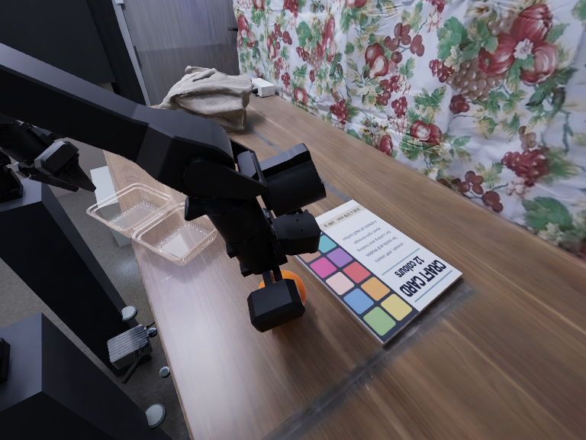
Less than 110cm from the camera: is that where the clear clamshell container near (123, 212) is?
yes
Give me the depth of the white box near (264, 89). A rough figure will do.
around 126cm
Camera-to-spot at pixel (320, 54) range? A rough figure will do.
around 100cm
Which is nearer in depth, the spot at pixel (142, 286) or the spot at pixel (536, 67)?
the spot at pixel (536, 67)
